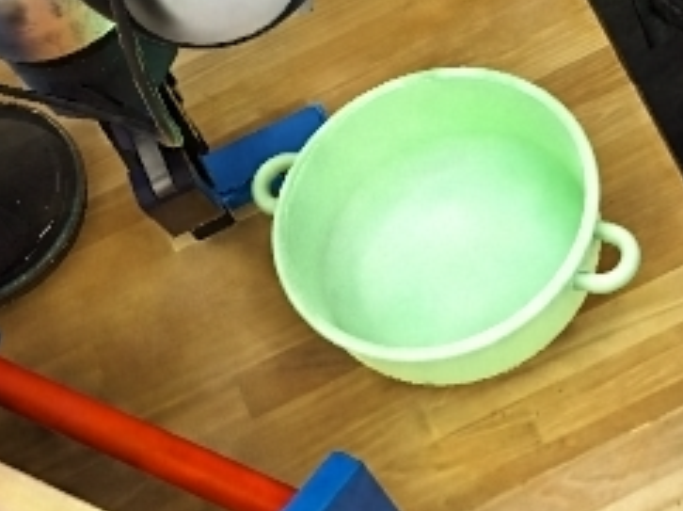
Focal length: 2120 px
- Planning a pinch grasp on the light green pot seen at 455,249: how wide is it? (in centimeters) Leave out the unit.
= 15.4
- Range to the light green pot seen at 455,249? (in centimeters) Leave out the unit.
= 102.8
